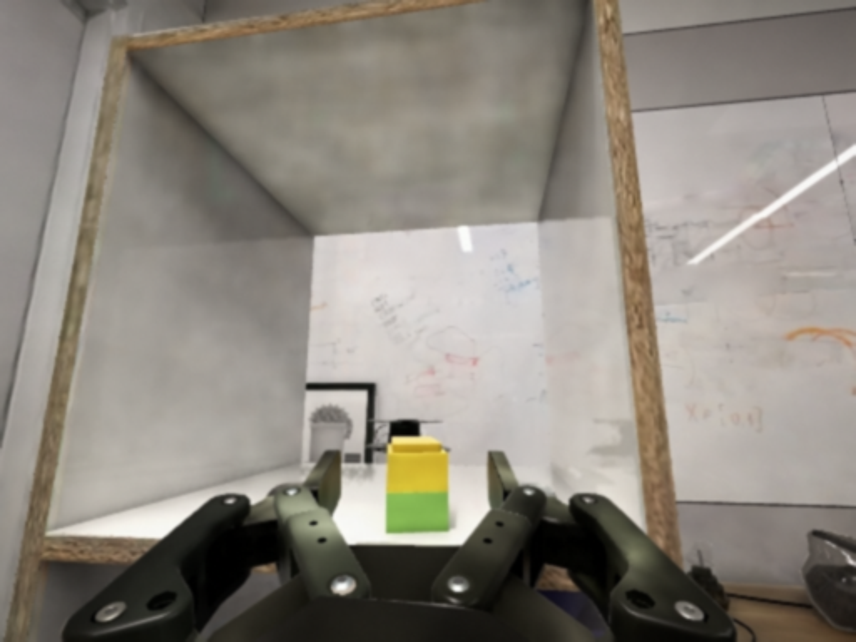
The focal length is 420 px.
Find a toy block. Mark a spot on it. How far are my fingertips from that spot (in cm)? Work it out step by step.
Where the fingertips would meet: pixel (415, 467), depth ≈ 19.5 cm
Toy block: pixel (418, 457), depth ≈ 21.9 cm
Forward = object depth − fingertip depth = 21.9 − 19.5 = 2.4 cm
Right of the fingertips ≈ 0.1 cm
Down from the fingertips ≈ 0.4 cm
Distance = √(forward² + right² + down²) = √(2.4² + 0.1² + 0.4²) = 2.4 cm
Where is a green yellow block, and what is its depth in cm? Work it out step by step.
Pixel: (400, 512)
Edges: (386, 512), (447, 512)
Apparent size = 447 − 386 = 61 px
Real size ≈ 3.1 cm
Depth = focal length × real size ÷ apparent size = 420 × 3.1 ÷ 61 = 21.3 cm
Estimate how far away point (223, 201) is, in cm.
36.5
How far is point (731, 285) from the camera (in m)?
1.238
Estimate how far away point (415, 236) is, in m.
1.409
